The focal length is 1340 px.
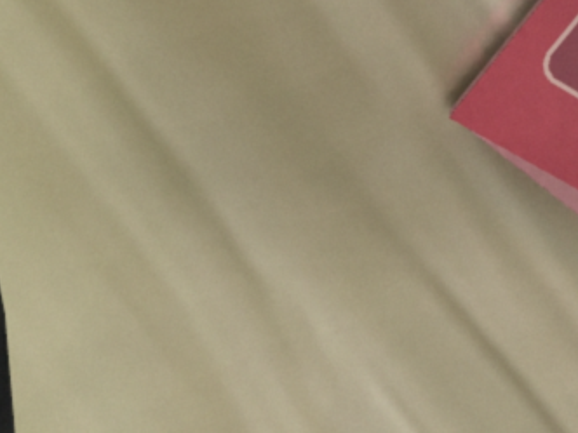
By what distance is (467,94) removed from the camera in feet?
0.766

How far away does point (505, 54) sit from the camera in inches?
9.04

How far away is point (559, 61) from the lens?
9.00 inches

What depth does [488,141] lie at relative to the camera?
23.8 cm

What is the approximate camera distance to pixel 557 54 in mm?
228

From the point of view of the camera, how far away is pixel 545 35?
0.745 ft
